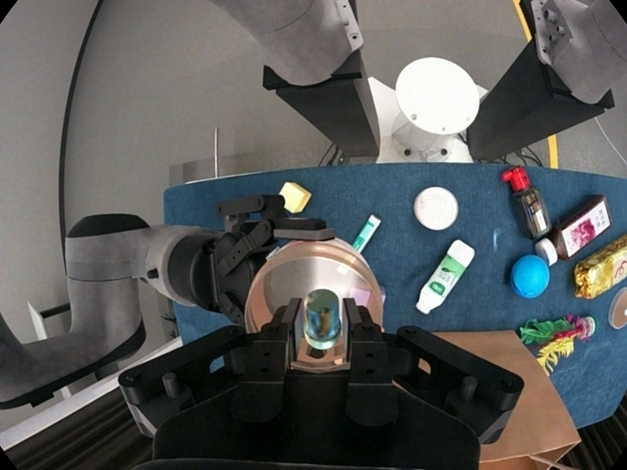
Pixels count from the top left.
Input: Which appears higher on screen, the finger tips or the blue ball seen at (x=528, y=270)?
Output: the blue ball seen at (x=528, y=270)
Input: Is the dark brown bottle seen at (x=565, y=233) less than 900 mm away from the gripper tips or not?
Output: yes
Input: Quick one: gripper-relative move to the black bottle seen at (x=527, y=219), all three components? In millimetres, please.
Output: right by 292 mm / up by 54 mm / forward by 161 mm
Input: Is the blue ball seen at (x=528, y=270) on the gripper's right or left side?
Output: right
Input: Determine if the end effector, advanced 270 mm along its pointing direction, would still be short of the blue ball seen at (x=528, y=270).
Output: no
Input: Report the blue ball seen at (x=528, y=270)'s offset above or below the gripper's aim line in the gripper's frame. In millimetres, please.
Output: down by 16 mm
